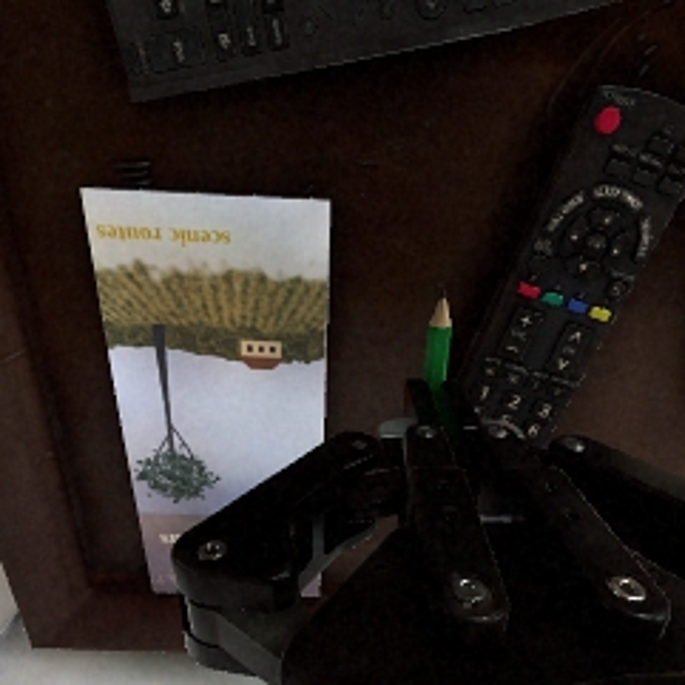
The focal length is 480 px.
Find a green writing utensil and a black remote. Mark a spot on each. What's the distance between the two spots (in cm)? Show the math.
Green writing utensil: pixel (444, 333), depth ~ 15.7 cm
Black remote: pixel (581, 288), depth ~ 19.4 cm
Difference across the image ~ 6.7 cm
Depth difference = 19.4 - 15.7 = 3.7 cm
Distance = sqrt(difference across the image**2 + depth difference**2) = sqrt(6.7**2 + 3.7**2) = 7.7 cm
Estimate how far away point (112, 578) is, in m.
0.294
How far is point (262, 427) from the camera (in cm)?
23.4
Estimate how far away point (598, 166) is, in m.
0.176
